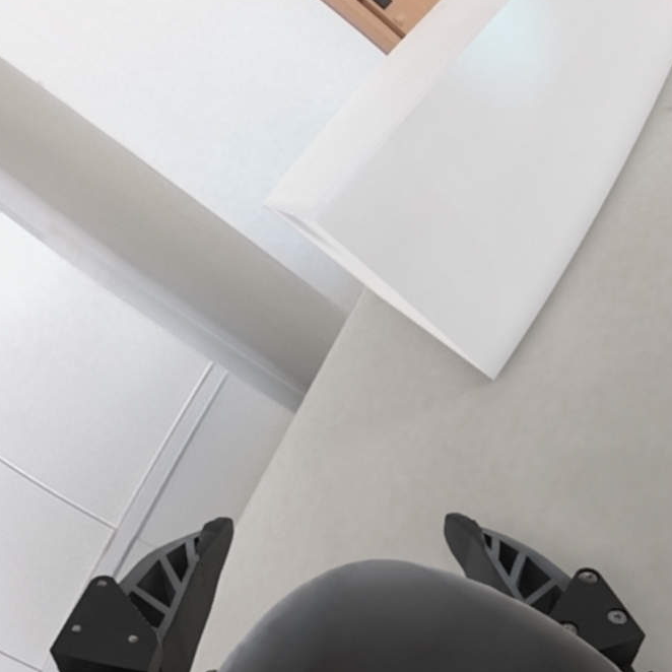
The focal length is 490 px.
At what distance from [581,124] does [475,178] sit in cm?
8.3

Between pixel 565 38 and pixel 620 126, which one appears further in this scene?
pixel 620 126

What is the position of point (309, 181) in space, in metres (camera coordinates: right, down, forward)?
(-0.017, -0.096, 0.290)

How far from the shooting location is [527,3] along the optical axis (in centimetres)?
20.5

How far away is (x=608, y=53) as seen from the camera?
0.747 feet

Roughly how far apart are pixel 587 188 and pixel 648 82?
0.105 metres

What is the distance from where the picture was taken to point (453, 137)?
0.212 meters

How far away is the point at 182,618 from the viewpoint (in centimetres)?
11.1

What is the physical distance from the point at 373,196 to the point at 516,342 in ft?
0.370

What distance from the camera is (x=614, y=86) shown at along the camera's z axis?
235mm

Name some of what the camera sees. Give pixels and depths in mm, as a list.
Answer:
- white box (574, 65): 221 mm

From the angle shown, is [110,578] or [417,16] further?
[417,16]

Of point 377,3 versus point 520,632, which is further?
point 377,3

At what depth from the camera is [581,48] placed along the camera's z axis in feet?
0.722

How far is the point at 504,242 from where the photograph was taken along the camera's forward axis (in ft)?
0.766

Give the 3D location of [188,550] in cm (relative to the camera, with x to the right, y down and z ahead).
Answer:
(-4.7, 6.8, 13.9)

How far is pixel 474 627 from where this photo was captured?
27 mm

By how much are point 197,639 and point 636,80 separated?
0.368 meters
